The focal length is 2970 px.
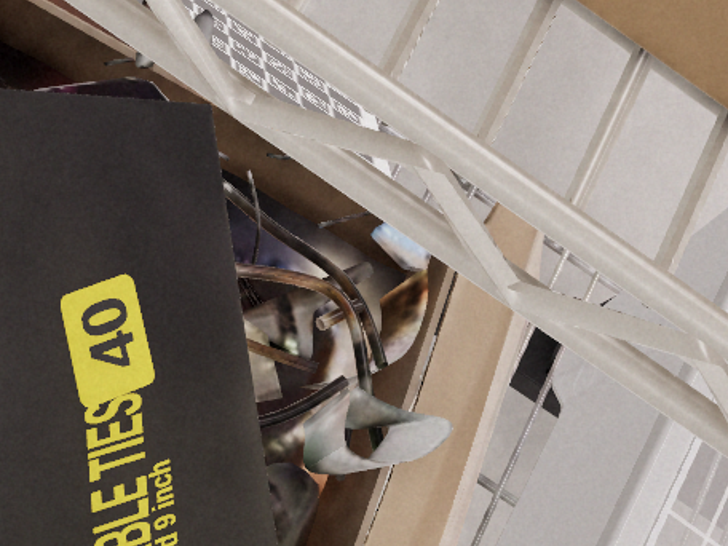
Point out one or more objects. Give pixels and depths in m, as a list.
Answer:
- black box (80, 356): 1.070 m

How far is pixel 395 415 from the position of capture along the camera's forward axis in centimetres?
116.8

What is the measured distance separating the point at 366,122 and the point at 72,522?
0.410 meters

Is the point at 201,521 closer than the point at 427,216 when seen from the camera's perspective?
No

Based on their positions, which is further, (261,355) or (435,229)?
(261,355)

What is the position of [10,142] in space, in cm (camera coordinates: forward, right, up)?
(106.5, -12.7, 4.7)

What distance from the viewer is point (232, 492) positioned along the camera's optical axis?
43.66 inches

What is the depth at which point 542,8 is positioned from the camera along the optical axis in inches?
20.40

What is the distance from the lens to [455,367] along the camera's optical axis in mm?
1226

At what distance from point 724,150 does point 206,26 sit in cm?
65.1

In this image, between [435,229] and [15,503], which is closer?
[435,229]

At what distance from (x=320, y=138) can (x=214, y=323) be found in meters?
0.619

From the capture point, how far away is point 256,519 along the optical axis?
111.5 cm

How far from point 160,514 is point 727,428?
57.0 centimetres

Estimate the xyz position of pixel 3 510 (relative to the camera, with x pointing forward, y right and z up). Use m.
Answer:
(1.036, -0.126, -0.083)

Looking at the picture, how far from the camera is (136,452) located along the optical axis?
3.546 ft

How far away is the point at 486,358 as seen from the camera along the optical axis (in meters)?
1.245

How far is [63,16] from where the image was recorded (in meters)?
1.187
